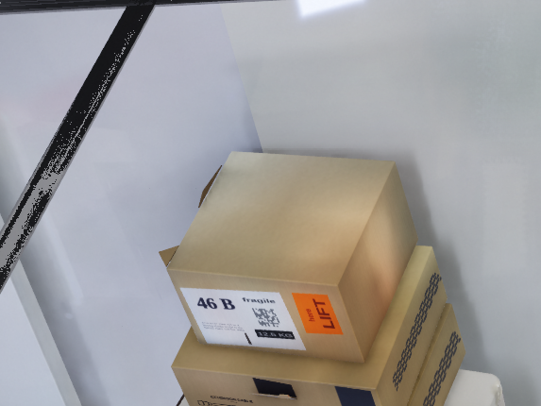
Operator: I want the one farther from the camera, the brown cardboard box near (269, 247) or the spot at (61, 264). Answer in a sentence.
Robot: The farther one is the spot at (61, 264).
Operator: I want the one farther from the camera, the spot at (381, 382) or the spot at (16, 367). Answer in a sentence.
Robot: The farther one is the spot at (16, 367).
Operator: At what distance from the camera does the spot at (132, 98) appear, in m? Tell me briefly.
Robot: 2.49 m.
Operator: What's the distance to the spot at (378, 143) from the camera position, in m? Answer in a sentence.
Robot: I'd estimate 2.43 m.
